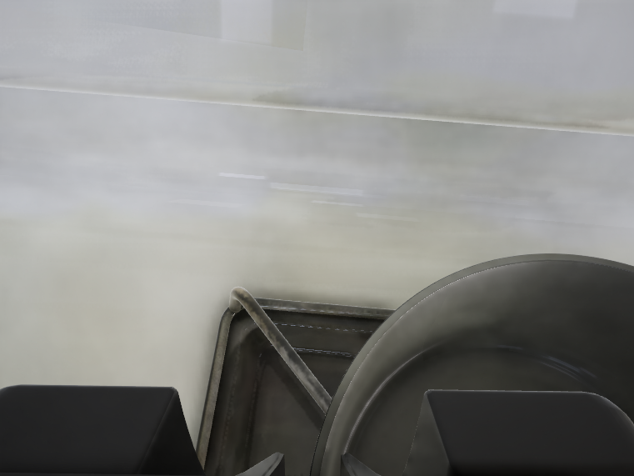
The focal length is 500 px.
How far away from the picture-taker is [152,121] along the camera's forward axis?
27.0 centimetres

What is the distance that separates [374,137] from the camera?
265mm

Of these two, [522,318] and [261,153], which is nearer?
[522,318]

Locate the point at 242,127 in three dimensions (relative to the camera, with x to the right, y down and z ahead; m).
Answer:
(-0.040, -0.059, 0.267)

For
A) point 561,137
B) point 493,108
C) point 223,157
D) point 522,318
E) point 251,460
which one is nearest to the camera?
point 493,108

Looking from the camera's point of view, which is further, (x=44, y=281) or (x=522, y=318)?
(x=44, y=281)

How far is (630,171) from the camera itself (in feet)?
0.886

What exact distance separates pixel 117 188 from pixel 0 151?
0.239 ft

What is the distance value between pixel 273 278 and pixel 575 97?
0.610ft

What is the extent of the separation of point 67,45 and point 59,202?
0.169 meters

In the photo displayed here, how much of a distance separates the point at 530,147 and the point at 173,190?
20.7 cm

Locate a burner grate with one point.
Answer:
(292, 358)

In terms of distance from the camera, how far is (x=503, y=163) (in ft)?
0.902

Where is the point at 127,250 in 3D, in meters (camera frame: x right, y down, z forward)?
(-0.115, 0.008, 0.306)

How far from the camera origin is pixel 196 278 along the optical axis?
0.298 m

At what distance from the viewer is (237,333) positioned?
0.281m

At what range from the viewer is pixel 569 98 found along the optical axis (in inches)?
6.65

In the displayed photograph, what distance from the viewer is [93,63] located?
0.576ft
